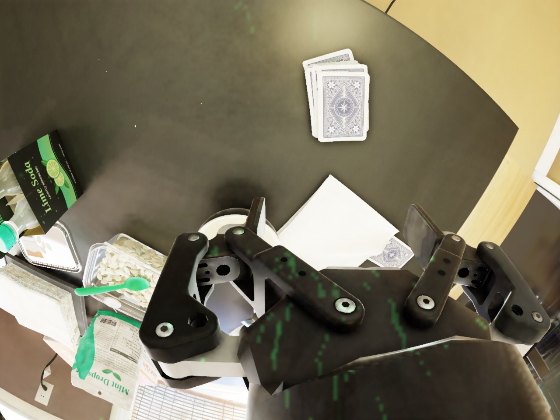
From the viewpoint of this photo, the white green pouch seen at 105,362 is 39.0 centimeters away.
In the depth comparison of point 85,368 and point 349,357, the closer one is point 349,357.
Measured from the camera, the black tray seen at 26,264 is 36.7 centimeters away.
